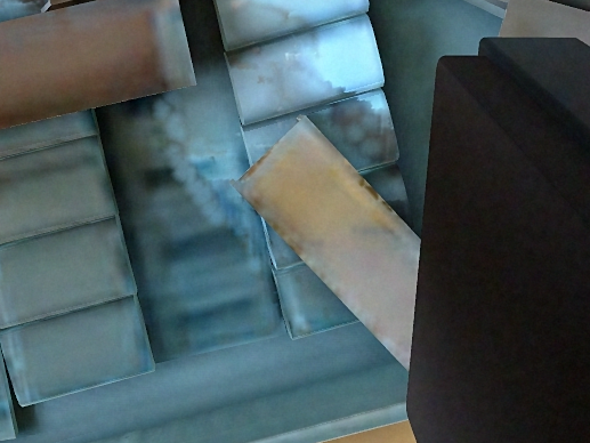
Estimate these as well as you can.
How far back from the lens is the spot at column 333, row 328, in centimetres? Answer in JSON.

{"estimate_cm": 15.7}

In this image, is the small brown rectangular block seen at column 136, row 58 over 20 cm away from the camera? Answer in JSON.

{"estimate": false}

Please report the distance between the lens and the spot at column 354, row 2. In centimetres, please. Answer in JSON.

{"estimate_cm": 15.1}

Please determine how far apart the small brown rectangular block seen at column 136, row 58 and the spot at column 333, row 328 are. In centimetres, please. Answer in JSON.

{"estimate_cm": 4.3}

